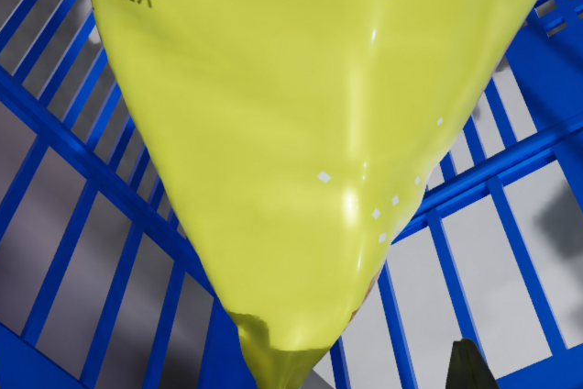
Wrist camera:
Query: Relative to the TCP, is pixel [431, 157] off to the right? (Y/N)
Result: Y
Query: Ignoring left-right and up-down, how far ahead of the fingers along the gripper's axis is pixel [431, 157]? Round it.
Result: Looking down the gripper's axis, the fingertips are behind pixel [431, 157] by 0.04m.
